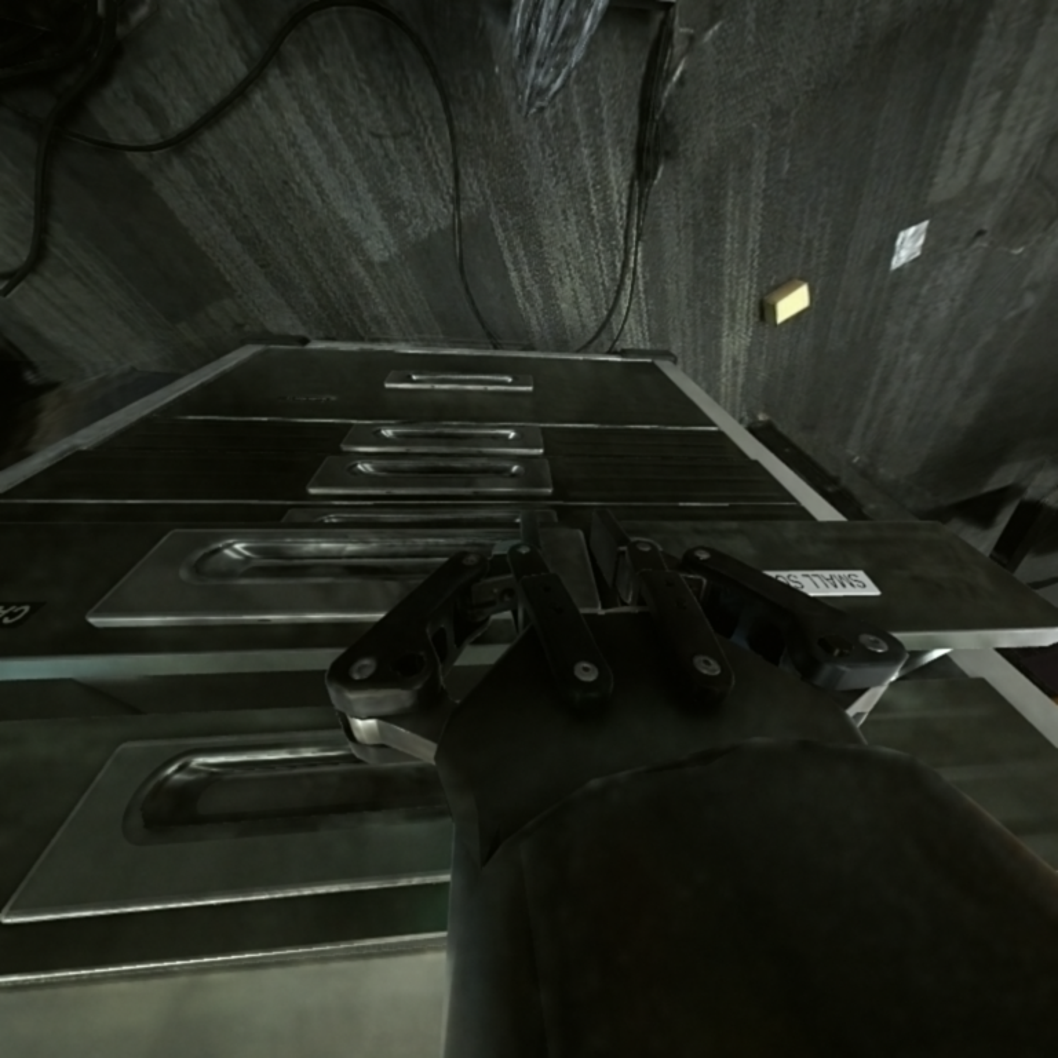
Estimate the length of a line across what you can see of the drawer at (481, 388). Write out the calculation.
True size: about 64.2 cm
Endpoints: (209, 382), (684, 393)
Size in the image = sqrt((684 - 209)^2 + (393 - 382)^2) = 475 px
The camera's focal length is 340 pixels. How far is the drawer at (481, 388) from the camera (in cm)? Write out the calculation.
Depth = focal length * true size / size in the image = 340 * 64.2 / 475 = 46.0 cm
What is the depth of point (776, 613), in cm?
9.5
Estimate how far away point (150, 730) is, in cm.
14.6
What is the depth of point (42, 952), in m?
0.102
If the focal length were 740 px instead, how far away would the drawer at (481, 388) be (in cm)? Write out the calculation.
Depth = focal length * true size / size in the image = 740 * 64.2 / 475 = 100.0 cm
